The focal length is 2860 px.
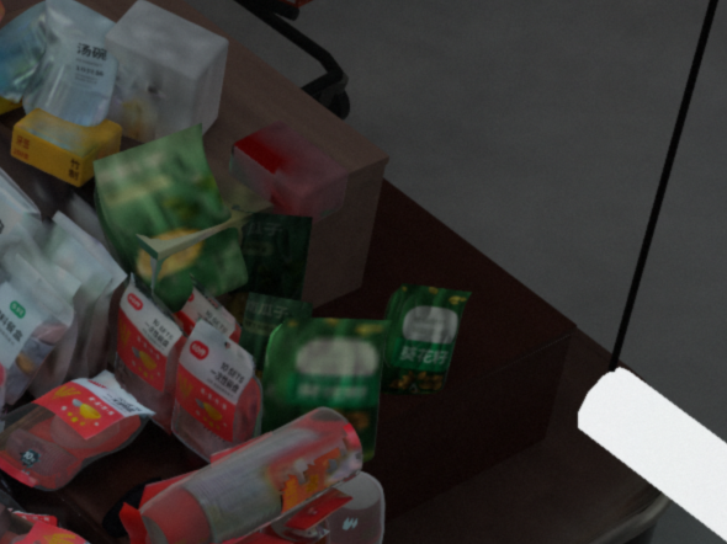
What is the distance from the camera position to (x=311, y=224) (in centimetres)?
469.0

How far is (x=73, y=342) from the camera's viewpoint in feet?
15.125

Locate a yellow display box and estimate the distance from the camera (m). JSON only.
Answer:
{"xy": [48, 137], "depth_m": 4.647}

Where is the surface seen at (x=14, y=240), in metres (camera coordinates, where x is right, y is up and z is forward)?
(-0.564, 0.051, 4.630)

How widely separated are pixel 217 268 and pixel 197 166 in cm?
17.0

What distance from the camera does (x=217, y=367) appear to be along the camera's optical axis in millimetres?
4477

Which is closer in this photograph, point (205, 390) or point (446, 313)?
point (205, 390)

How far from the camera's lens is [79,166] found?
4.632 metres

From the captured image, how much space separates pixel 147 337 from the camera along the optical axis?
14.916ft

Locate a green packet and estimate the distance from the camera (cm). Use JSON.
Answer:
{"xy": [155, 191], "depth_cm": 460.8}

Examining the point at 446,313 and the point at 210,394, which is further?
the point at 446,313

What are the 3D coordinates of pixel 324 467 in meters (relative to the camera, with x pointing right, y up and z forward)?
(-0.059, -0.296, 4.347)

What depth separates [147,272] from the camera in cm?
459.8

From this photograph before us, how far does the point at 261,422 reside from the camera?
4569mm

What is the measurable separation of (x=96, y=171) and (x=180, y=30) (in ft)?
1.067

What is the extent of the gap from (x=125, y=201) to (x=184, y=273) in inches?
5.95

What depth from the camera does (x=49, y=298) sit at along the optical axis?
14.997ft

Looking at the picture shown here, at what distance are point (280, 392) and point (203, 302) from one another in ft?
0.654
